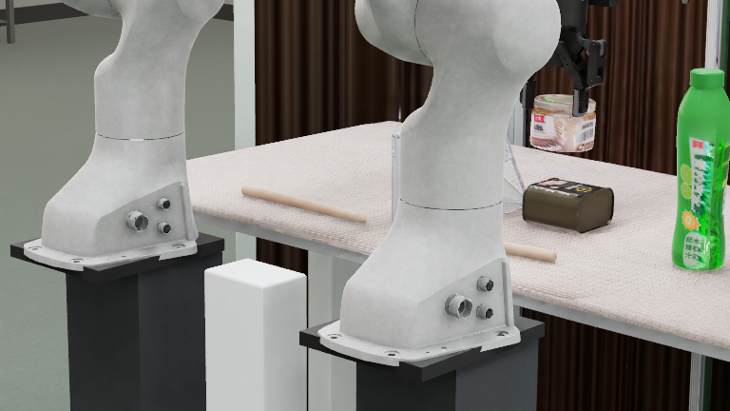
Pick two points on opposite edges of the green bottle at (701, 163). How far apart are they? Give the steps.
Actual size ≈ 22.0 cm
Opposite edges: (697, 270), (705, 88)
Apparent size = √((705 - 697)² + (270 - 88)²) = 182 px
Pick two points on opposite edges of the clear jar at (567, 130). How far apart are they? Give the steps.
Actual size ≈ 8.7 cm
Opposite edges: (530, 128), (594, 133)
Apparent size = √((594 - 530)² + (133 - 128)²) = 64 px
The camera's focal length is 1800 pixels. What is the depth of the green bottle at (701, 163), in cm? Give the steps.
Distance from the camera = focal length · actual size / apparent size = 1800 · 22.0 / 182 = 217.6 cm
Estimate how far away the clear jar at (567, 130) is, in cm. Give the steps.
Distance from the camera = focal length · actual size / apparent size = 1800 · 8.7 / 64 = 244.7 cm
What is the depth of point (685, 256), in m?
2.177
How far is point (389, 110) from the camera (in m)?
3.087
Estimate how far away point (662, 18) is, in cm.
272.1
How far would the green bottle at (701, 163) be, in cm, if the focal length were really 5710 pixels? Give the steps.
Distance from the camera = focal length · actual size / apparent size = 5710 · 22.0 / 182 = 690.2 cm
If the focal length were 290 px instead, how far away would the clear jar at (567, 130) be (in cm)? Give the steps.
Distance from the camera = focal length · actual size / apparent size = 290 · 8.7 / 64 = 39.4 cm
